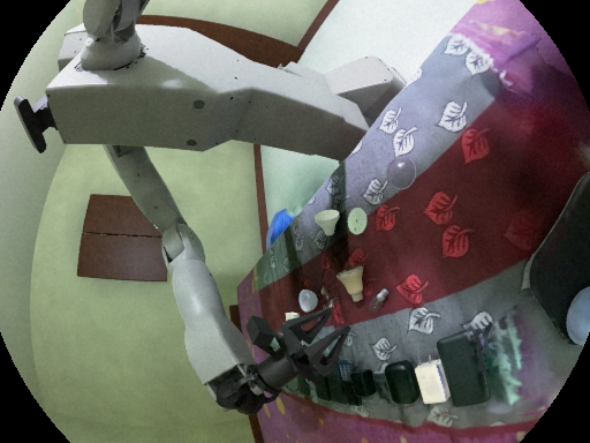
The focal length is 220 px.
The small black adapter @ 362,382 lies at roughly thirteen inches from the camera.
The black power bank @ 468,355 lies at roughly seven inches from the camera.
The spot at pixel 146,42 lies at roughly thirteen inches from the camera.
